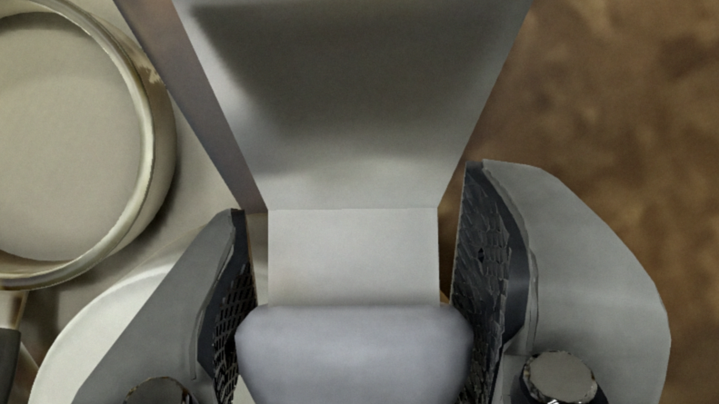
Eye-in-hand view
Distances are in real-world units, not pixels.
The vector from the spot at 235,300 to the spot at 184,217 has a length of 16 cm.
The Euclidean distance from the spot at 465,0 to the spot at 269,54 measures 5 cm.
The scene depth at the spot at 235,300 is 11 cm.
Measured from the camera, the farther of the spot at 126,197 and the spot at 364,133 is the spot at 126,197.
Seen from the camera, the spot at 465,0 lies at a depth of 15 cm.
